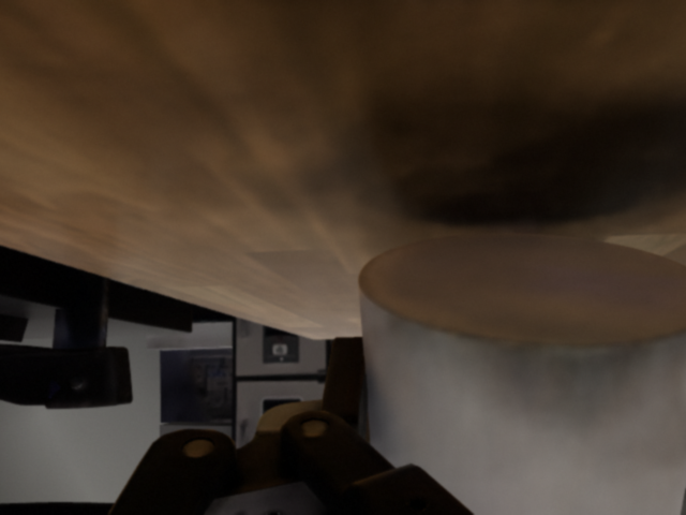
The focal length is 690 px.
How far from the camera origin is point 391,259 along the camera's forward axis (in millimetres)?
157

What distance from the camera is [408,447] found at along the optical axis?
5.15 inches

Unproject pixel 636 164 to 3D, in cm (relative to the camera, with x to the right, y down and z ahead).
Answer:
(5.4, -1.7, 12.5)

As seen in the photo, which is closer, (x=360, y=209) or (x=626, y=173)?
(x=626, y=173)

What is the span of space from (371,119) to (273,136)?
1.7 centimetres

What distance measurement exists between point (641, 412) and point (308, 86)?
78mm

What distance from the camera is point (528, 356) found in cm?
11.1

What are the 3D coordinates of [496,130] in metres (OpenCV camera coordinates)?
(0.024, -0.020, 0.107)

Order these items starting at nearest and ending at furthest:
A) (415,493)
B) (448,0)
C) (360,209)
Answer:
(448,0) < (415,493) < (360,209)

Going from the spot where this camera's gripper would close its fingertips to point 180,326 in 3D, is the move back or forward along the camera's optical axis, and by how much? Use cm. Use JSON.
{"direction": "forward", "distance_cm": 28.1}

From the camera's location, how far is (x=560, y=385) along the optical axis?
0.11 m

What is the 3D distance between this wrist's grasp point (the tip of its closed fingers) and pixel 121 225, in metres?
0.10

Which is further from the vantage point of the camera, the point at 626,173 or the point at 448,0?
the point at 626,173

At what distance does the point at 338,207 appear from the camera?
156 mm

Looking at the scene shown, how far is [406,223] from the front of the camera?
174mm

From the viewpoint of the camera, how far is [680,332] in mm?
114

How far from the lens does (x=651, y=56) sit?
0.269ft

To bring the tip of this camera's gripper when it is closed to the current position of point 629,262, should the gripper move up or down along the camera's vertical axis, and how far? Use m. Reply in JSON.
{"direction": "up", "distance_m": 0.024}

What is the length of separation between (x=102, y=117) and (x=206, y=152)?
2.0cm

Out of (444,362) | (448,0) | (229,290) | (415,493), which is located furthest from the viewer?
(229,290)

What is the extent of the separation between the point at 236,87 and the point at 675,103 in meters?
0.06

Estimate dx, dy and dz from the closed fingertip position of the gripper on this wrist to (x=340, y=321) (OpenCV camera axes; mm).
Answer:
(-43, 20, 323)

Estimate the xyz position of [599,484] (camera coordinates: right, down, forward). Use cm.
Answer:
(4.5, 4.0, 11.8)

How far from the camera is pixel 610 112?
10.0 cm

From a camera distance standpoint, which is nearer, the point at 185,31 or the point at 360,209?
the point at 185,31

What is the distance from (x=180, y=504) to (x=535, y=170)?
84 mm

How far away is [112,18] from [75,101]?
25 mm
